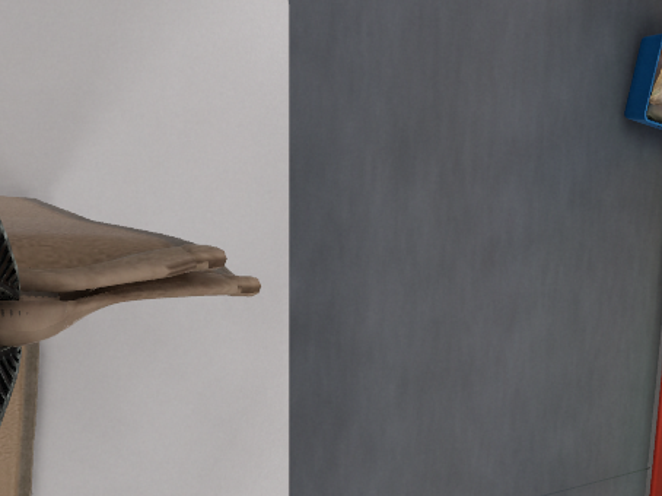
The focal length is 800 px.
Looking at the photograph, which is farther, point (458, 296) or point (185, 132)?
point (458, 296)

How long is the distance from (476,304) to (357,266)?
34.3 cm

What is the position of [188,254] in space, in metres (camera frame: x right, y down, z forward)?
(-0.040, 0.002, 0.224)

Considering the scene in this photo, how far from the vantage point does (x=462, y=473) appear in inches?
75.67

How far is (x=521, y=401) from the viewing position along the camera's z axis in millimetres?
1982

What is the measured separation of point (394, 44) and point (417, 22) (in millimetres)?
72

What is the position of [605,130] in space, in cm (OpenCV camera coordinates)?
(66.9, -28.4, 198.3)

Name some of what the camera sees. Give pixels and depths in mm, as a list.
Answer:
- blue bin (645, 79): 1957 mm

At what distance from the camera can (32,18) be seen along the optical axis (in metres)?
0.575

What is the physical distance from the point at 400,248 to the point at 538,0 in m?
0.638

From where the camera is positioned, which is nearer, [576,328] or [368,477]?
[368,477]

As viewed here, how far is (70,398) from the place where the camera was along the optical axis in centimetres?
62.8

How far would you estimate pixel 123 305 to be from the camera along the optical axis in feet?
2.091

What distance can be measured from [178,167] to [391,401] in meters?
1.240

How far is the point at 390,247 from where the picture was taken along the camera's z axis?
1.721 metres

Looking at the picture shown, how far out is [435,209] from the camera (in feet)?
5.792

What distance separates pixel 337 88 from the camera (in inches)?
63.15

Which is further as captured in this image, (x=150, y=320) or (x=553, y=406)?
(x=553, y=406)
